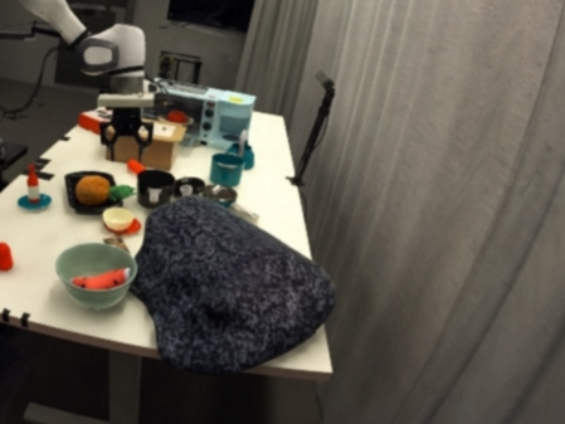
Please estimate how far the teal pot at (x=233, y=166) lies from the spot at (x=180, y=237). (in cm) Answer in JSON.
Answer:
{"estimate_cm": 59.3}
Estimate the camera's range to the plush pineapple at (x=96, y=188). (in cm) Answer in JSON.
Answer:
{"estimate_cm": 121.1}
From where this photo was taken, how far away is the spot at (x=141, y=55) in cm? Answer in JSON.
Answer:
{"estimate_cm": 105.9}
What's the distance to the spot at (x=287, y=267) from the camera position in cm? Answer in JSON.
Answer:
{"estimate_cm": 93.3}
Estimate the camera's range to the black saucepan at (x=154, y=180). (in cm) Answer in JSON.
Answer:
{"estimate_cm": 136.5}
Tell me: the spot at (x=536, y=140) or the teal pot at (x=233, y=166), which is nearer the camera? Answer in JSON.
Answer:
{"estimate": "spot at (x=536, y=140)"}
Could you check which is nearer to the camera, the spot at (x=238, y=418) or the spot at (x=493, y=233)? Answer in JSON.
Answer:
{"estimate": "spot at (x=493, y=233)"}
